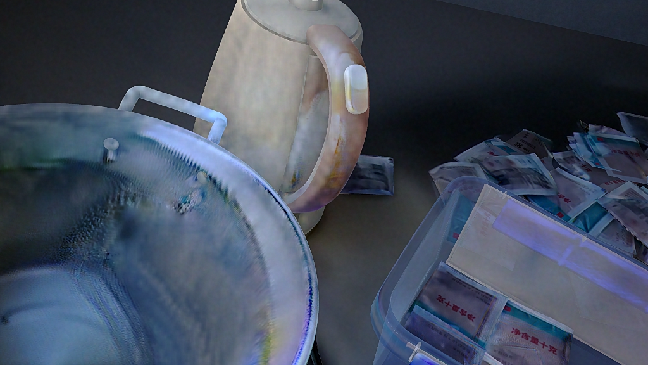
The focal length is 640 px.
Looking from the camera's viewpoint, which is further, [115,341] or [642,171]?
[642,171]

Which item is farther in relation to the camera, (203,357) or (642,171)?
(642,171)

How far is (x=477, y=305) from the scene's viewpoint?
2.202 feet

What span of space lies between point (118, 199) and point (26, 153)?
0.260 feet

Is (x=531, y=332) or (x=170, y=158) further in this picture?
(x=531, y=332)

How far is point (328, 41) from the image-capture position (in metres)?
0.512

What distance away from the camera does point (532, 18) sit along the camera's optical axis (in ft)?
4.345

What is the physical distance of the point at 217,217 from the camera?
1.720 ft

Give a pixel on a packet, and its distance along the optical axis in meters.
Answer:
[513,178], 0.846 meters

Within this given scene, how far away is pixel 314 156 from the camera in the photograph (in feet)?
1.922

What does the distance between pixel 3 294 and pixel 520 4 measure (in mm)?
1107

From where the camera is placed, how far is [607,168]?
0.917 m

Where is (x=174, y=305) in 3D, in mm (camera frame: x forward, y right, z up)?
(569, -131, -109)

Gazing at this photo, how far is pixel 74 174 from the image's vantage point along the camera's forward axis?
528 mm

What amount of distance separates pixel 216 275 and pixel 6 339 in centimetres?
17.2

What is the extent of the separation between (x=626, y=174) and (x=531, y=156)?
0.470 ft

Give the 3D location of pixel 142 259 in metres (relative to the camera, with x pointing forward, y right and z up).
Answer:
(0.574, -0.162, -0.068)

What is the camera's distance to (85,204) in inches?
21.38
